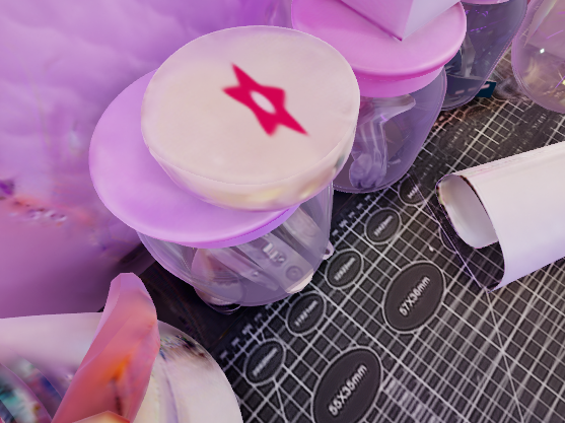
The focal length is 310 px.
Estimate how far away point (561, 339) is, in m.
0.210
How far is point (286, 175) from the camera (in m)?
0.095
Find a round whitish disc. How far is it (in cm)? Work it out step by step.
Location: (220, 140)
Opposite edges: (143, 98), (354, 136)
Span in the image = √((354 - 143)² + (136 - 98)²) = 214 px
True span ≈ 7.3 cm
Depth = focal length × true span / span in the image = 310 × 7.3 / 214 = 10.6 cm
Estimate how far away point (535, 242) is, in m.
0.194
